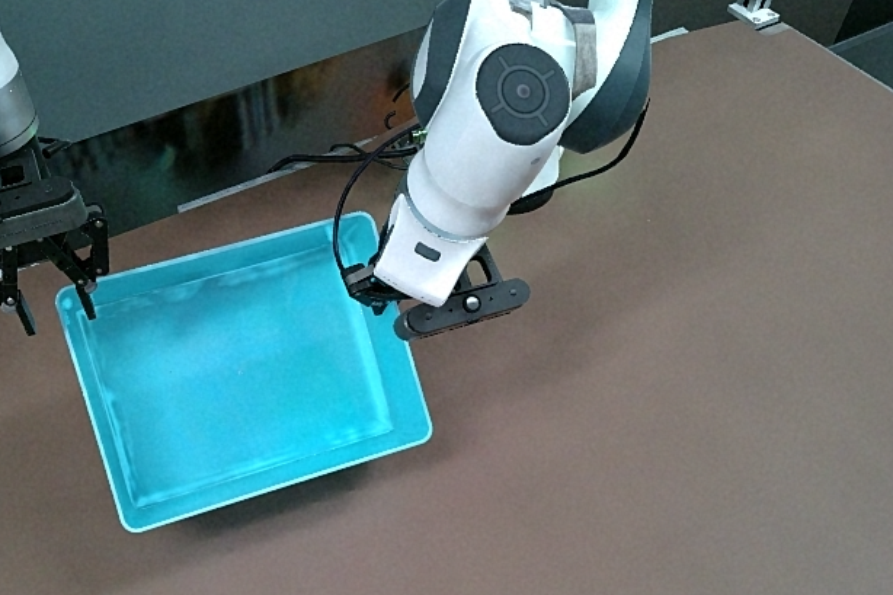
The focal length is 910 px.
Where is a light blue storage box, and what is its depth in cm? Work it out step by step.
Position in the image: (277, 393)
Edges: (210, 250), (281, 487)
Apparent size = √((281 − 210)² + (487 − 250)²) = 247 px
Actual size ≈ 24.4 cm
Distance from the camera = focal length × actual size ÷ apparent size = 910 × 24.4 ÷ 247 = 89.9 cm
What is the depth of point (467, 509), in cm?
100.0
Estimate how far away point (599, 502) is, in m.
1.001
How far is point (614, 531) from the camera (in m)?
0.979
